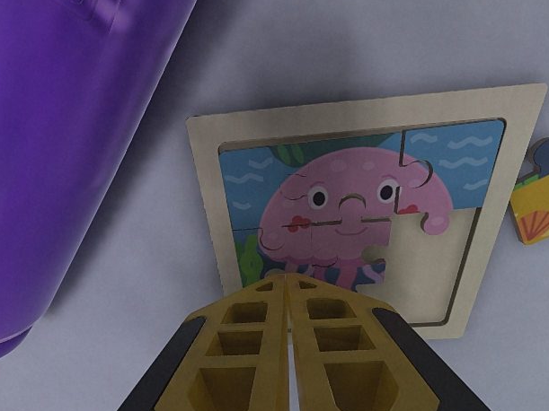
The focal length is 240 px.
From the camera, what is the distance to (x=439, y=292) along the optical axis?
0.107 m

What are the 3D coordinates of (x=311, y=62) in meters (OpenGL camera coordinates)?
(0.011, 0.044, -0.074)

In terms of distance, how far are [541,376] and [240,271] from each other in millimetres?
179

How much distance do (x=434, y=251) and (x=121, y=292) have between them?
140 mm

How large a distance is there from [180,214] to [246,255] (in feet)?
0.102

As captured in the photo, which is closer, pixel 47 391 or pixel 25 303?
pixel 25 303

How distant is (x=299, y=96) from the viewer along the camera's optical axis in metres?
0.078

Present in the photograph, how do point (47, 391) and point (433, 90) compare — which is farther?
point (47, 391)

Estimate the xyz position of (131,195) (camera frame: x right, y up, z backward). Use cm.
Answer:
(-5.6, 0.4, -9.3)

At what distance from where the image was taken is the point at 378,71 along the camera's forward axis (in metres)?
0.075

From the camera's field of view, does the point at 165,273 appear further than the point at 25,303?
Yes

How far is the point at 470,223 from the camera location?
93 mm

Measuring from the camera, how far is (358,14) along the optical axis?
0.070 m

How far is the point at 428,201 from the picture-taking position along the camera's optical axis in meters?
0.087

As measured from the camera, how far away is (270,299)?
69 mm

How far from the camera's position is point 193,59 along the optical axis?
7.4 centimetres

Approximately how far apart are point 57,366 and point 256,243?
148mm
